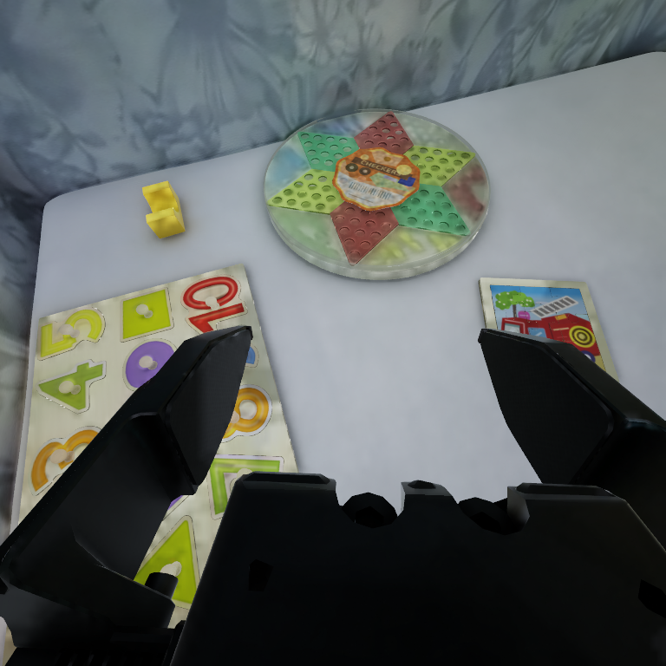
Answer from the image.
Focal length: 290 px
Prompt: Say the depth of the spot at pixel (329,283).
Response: 317 millimeters

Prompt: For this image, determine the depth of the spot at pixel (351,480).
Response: 238 millimeters

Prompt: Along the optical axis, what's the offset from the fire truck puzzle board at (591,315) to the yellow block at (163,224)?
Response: 48 millimeters

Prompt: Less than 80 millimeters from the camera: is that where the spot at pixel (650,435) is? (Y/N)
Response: Y

